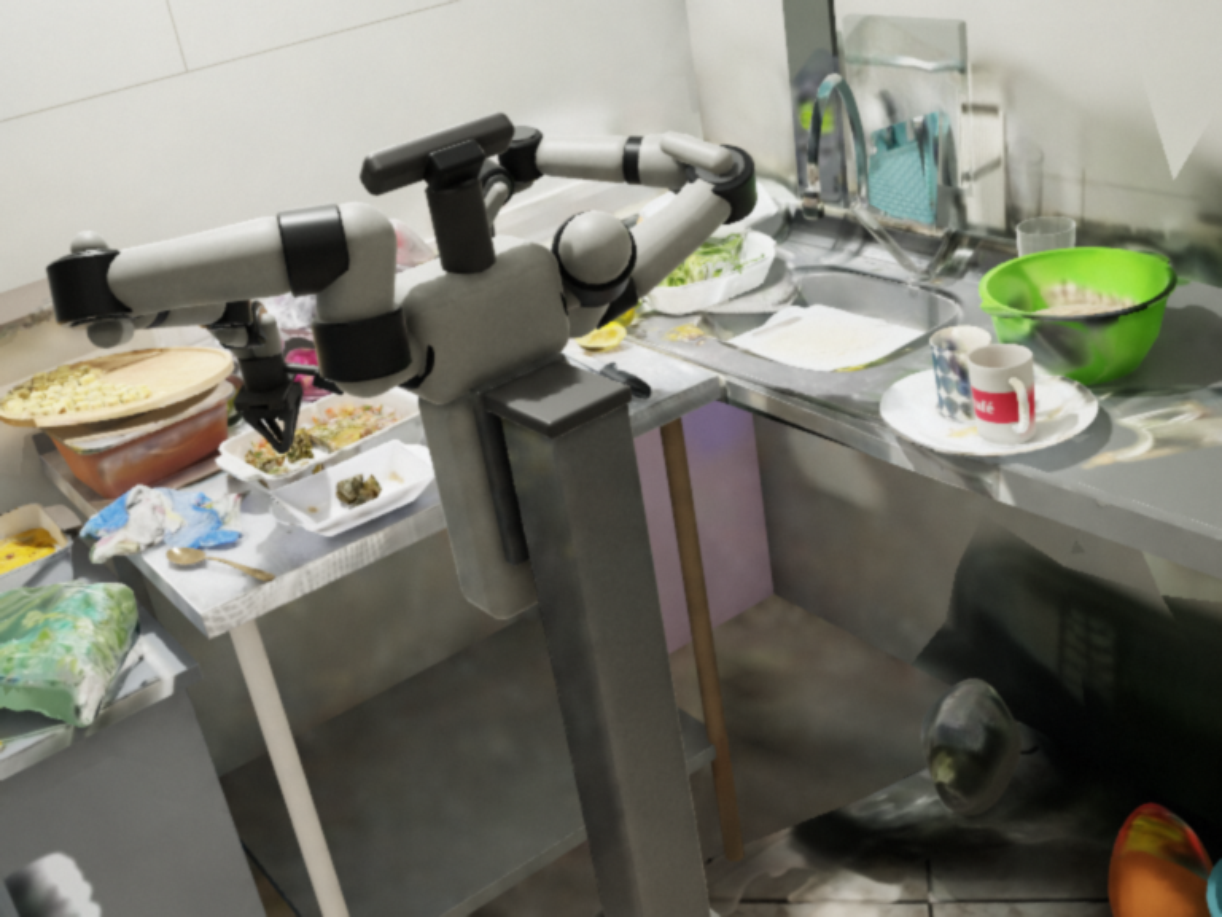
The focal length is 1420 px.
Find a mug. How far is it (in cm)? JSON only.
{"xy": [998, 384], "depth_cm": 178.5}
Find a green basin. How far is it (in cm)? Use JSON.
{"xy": [1114, 308], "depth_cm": 206.6}
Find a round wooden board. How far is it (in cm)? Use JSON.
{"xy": [159, 373], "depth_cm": 212.2}
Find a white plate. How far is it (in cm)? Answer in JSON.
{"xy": [918, 401], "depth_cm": 195.0}
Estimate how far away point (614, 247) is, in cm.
154.4
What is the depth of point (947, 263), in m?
2.40
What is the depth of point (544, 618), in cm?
161.8
